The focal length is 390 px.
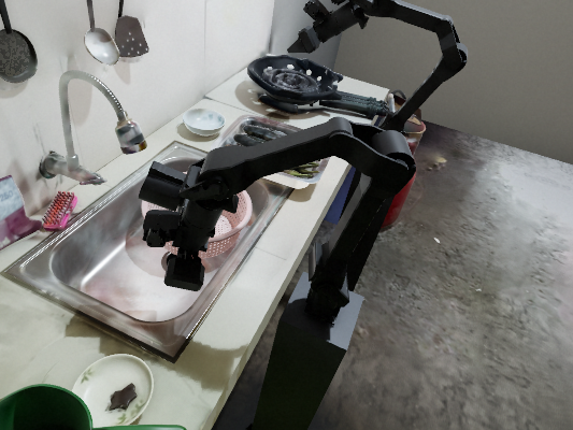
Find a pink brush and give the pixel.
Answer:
(66, 202)

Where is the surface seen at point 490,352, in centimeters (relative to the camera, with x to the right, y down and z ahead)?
(86.0, 57.8, 169.3)

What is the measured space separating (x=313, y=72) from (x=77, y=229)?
1.06 m

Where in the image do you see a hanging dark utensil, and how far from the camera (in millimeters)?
(13, 68), 705 millimeters

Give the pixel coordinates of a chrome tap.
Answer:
(70,168)

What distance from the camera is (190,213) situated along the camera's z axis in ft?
2.05

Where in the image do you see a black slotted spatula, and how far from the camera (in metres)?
(128, 46), 0.936 metres

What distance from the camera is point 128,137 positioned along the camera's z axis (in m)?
0.71

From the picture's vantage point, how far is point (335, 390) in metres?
1.46

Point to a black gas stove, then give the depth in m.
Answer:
(287, 81), 1.438 m

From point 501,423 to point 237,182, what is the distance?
148.1 centimetres

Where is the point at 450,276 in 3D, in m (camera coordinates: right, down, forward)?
(0.818, 0.308, 1.991)

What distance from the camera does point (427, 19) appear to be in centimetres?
97.6

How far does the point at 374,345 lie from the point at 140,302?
106.6 centimetres

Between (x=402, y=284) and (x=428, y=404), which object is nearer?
(x=428, y=404)

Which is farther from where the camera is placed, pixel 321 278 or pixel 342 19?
pixel 342 19

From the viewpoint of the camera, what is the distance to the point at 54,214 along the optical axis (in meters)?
0.85

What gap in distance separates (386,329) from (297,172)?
959 millimetres

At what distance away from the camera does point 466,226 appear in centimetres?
231.8

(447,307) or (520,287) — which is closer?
(447,307)

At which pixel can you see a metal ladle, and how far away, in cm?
[96, 46], 83.3 cm

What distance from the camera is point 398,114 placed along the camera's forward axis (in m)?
1.14

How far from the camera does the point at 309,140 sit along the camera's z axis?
1.757ft
